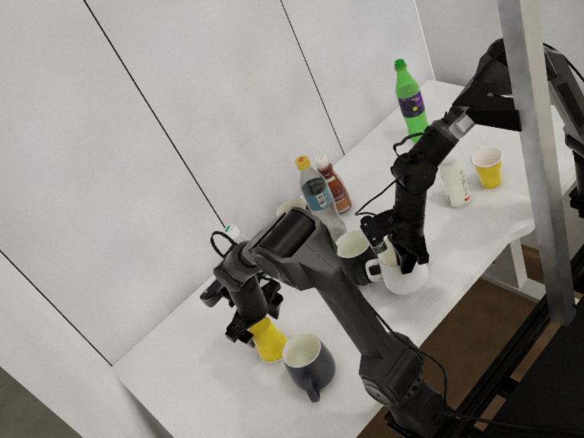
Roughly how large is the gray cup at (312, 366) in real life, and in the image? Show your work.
True span ≈ 11.4 cm
Edges: (287, 342), (329, 383)
Span in pixels = √((329 - 287)² + (383 - 342)²) = 59 px
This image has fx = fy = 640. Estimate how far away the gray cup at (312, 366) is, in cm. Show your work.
Depth = focal length · true span / span in pixels = 640 · 11.4 / 59 = 123.7 cm
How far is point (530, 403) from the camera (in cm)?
109.4
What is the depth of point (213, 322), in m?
1.481
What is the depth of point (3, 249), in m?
1.235
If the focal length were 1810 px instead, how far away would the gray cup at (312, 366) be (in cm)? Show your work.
Depth = focal length · true span / span in pixels = 1810 · 11.4 / 59 = 349.7 cm
